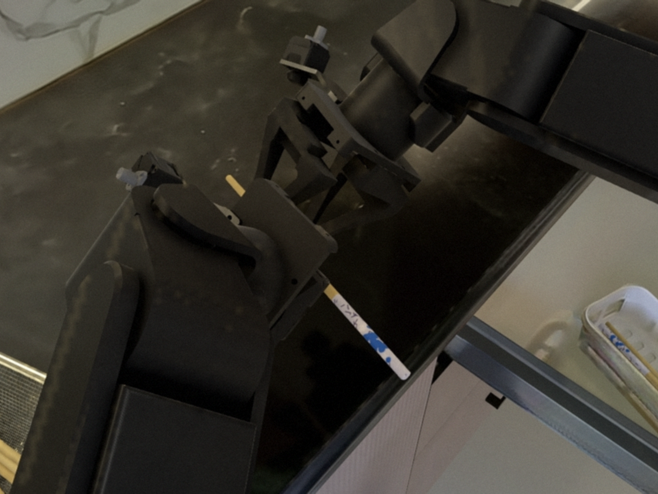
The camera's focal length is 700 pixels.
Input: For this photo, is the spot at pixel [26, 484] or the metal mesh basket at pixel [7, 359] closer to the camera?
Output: the spot at pixel [26, 484]
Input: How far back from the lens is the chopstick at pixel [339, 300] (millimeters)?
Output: 488 mm
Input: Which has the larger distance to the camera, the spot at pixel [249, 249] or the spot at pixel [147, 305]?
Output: the spot at pixel [249, 249]
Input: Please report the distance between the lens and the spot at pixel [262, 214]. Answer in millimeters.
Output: 409 mm
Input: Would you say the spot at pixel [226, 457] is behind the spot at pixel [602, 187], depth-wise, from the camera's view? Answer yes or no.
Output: no
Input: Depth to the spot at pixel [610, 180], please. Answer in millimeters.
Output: 425 mm
